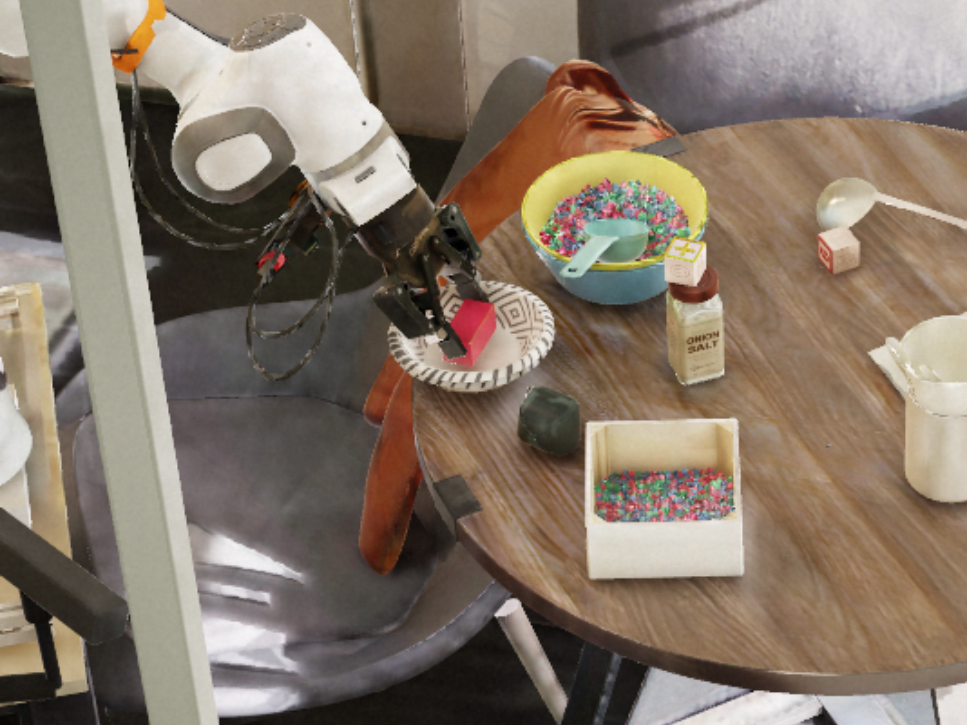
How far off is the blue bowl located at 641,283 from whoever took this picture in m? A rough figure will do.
Around 2.9 meters.

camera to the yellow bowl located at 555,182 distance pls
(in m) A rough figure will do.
3.0 meters from the camera.

